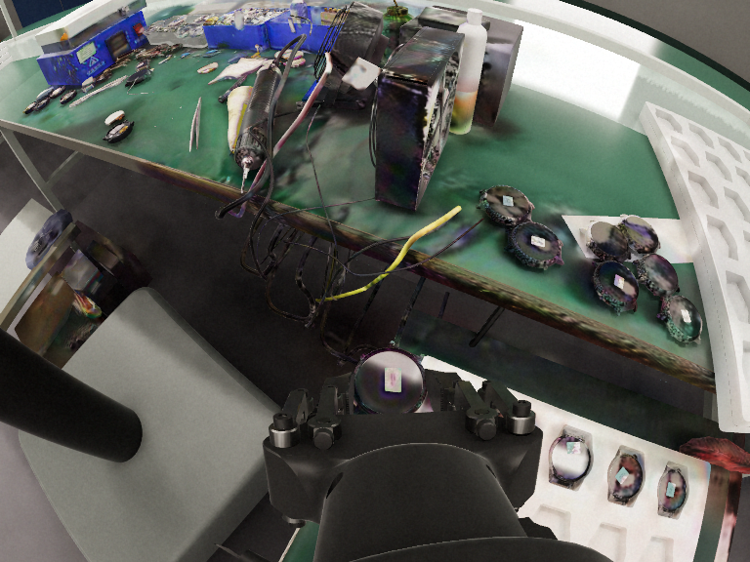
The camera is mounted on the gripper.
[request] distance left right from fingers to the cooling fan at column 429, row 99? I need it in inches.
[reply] Right by 1.1in.
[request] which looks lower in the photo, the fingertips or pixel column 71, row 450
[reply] Pixel column 71, row 450.
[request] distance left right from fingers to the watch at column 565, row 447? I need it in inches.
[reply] Right by 6.4in.
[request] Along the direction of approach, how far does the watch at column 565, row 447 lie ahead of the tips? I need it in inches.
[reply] About 2.1in.
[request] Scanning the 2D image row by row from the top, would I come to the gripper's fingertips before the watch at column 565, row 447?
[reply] Yes.
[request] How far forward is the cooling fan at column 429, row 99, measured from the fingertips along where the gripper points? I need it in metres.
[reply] About 0.009m.
